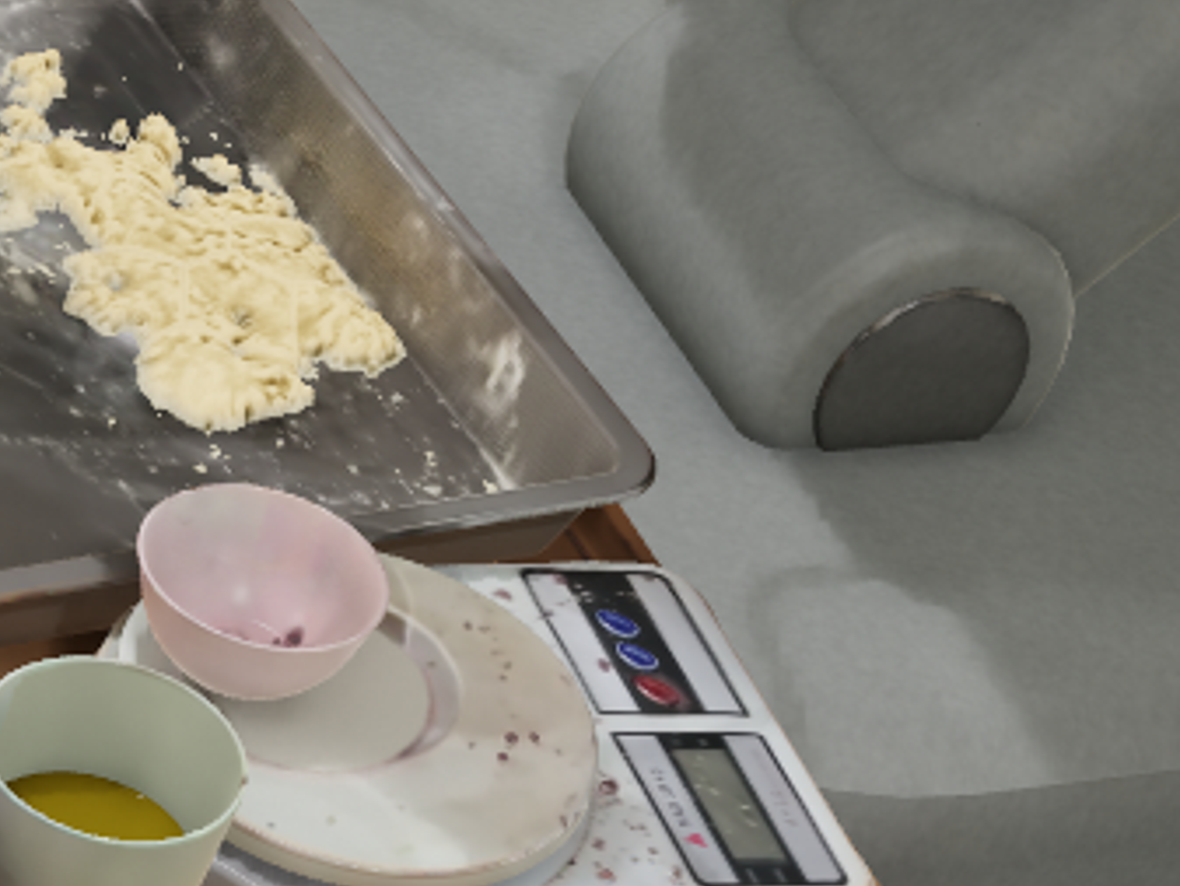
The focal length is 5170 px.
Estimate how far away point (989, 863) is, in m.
2.015
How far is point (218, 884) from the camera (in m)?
1.658
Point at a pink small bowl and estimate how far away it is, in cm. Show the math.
Position in the image: (250, 593)
Endpoints: (143, 591), (387, 591)
Size in the image = 387 - 143 = 244 px
Physical size ~ 8.4 cm
Distance from the camera = focal length * physical size / size in the image = 5170 * 8.4 / 244 = 178.0 cm
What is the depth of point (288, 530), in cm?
173.2
